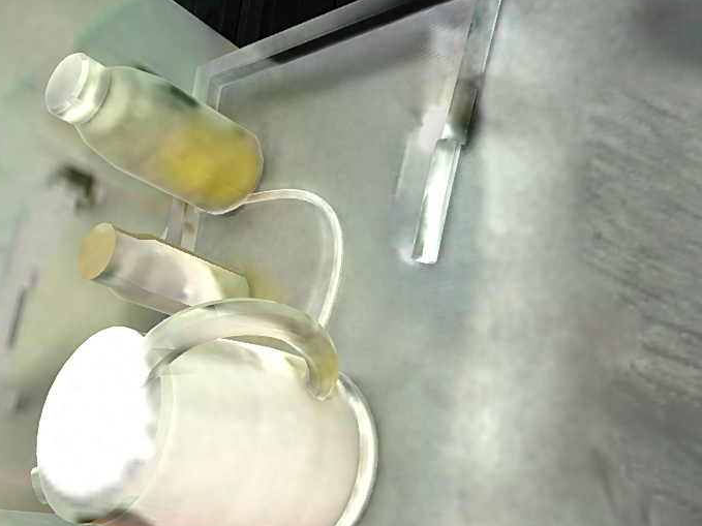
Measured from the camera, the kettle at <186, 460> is 0.481 metres away.
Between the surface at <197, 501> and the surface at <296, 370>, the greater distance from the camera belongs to the surface at <296, 370>.
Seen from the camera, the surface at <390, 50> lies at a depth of 0.750 metres.
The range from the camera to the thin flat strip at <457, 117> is 0.666 metres.
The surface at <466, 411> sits 0.577 metres from the camera.
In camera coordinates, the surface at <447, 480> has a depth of 0.569 metres.
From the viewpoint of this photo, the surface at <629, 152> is 0.562 metres away.
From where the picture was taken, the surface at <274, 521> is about 0.538 metres away.
